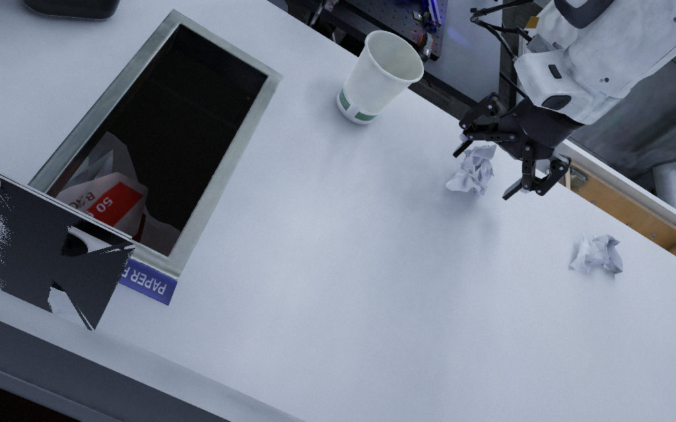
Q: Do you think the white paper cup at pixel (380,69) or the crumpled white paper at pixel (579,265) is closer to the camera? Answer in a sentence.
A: The white paper cup is closest.
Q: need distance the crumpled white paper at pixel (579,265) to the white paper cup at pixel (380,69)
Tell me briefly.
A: approx 439 mm
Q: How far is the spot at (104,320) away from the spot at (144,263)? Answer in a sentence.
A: They're about 67 mm apart.
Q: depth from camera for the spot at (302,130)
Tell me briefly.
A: 773 mm, roughly.
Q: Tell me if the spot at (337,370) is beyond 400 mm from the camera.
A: yes
